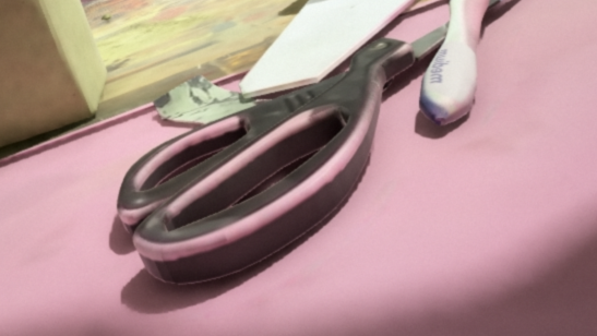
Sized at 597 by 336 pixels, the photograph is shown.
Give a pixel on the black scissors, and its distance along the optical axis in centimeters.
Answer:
[221,237], 15.6 centimeters

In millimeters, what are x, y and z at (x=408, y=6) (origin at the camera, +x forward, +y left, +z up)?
(309, -48, 71)

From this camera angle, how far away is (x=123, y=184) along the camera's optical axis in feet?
0.683

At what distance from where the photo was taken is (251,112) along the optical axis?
0.230 m

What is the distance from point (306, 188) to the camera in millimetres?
164

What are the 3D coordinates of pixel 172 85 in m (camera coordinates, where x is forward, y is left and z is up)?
(0.321, 0.057, 0.037)

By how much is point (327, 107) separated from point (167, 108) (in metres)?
0.103

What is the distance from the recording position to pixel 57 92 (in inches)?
12.00

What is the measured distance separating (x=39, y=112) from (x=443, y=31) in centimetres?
17.4

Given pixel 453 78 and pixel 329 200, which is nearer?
pixel 329 200

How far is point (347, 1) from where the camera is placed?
1.132 ft

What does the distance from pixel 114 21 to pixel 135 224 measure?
39.9 centimetres

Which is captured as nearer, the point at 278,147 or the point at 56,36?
the point at 278,147

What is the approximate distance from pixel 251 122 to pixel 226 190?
0.134ft

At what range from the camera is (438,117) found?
192 millimetres

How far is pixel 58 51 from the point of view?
299mm

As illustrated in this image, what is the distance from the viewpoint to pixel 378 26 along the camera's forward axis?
0.288m

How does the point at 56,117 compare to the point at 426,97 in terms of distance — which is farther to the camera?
the point at 56,117
